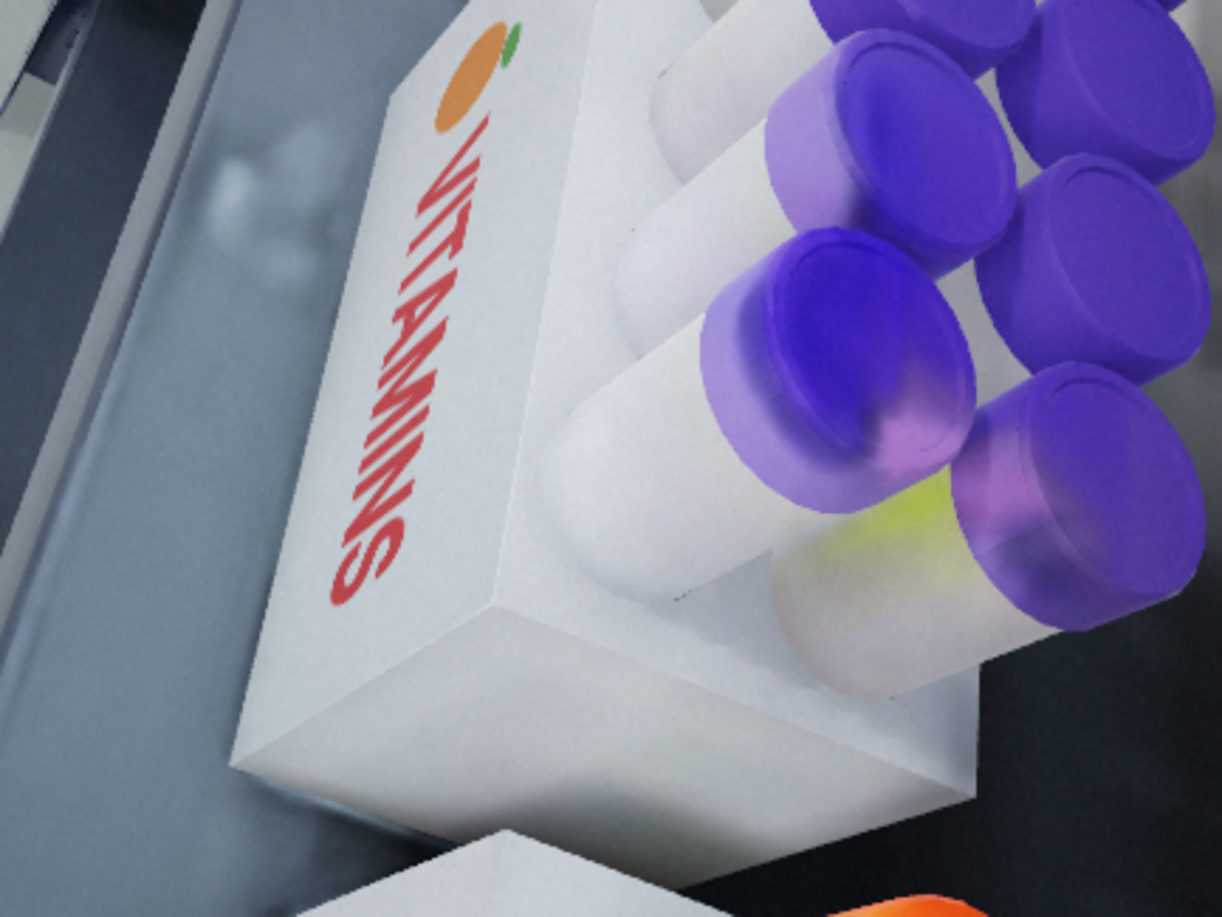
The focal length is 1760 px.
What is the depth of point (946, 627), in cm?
23.4
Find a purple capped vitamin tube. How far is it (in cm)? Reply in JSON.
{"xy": [859, 413], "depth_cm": 20.2}
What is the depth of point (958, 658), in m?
0.240
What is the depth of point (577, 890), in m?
0.216
